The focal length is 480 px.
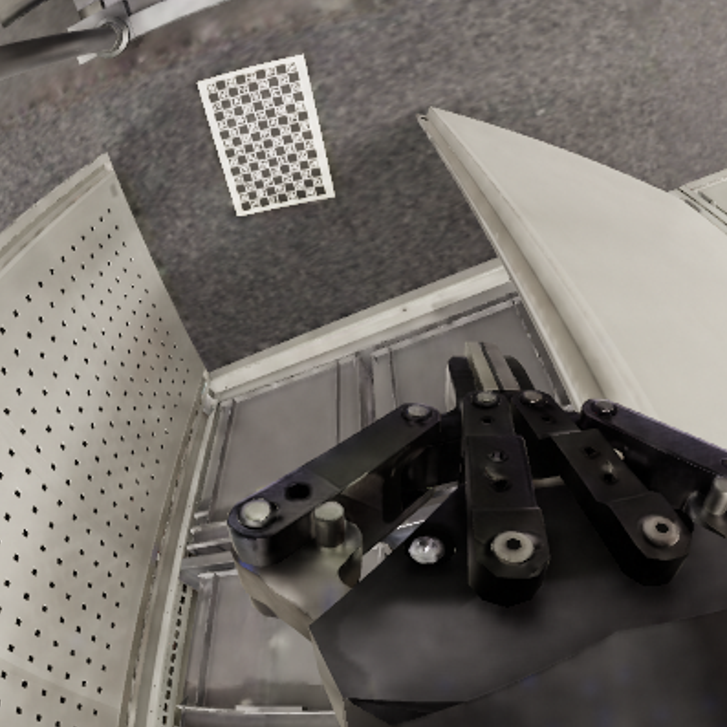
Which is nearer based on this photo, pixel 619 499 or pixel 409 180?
pixel 619 499

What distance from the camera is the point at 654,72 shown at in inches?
28.56

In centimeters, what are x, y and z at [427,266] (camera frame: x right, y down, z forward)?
(14.4, -21.6, 104.0)

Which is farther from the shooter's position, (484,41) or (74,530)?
(484,41)

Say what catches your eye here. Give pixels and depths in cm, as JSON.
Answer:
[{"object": "calibration sheet", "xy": [286, 143], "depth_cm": 84.4}]

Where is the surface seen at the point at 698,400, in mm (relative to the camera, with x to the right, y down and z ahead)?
(194, 25, 228)

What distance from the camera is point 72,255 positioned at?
67.4cm

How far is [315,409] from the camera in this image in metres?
1.019

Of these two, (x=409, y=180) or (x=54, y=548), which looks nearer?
(x=54, y=548)

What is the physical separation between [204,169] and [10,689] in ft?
3.101

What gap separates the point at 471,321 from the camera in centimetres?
101.0

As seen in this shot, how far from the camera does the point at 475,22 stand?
2.268 feet

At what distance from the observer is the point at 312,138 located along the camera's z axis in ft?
2.751

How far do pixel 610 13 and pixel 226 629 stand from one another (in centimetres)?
134.9

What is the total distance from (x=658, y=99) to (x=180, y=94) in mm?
988

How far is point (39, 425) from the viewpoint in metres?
0.557

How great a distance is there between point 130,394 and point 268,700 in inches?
22.90

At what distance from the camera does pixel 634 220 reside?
1.679ft
